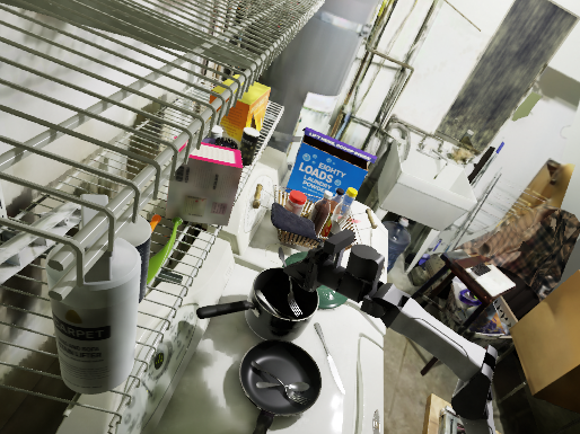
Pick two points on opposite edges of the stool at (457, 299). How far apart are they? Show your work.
Physical span ≈ 35.3 cm
Opposite edges: (432, 276), (476, 318)
Span in pixels = sqrt((476 - 432)^2 + (318 - 276)^2) = 61 px
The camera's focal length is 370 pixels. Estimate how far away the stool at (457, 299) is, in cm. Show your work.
Distance from the camera = focal length * physical span / span in pixels = 370 * 35.3 / 61 = 214.1 cm
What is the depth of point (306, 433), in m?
0.851
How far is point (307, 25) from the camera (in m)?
1.434
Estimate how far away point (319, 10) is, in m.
1.402
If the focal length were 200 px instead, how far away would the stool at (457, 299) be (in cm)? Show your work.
Distance from the camera = focal length * physical span / span in pixels = 200 * 35.3 / 61 = 115.7 cm
